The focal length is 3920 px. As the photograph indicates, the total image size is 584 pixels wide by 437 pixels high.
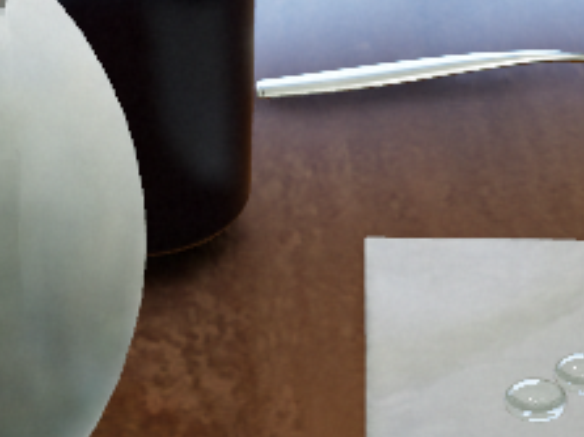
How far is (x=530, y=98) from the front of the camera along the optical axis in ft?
4.387

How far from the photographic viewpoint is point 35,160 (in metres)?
0.593

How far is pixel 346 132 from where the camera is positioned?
1.318 meters

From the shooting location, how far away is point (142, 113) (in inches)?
47.36

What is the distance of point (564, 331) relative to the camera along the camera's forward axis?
1214 millimetres

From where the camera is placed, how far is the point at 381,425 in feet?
3.839

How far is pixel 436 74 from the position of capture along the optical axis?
4.373 feet

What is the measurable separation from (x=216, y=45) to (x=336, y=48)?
0.547 ft

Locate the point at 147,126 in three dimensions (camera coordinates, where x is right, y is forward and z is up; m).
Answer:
(-0.044, 1.206, 0.028)

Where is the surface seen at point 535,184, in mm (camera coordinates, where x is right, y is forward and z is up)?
(80, 1290, 11)

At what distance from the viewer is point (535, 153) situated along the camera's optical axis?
130.6 cm
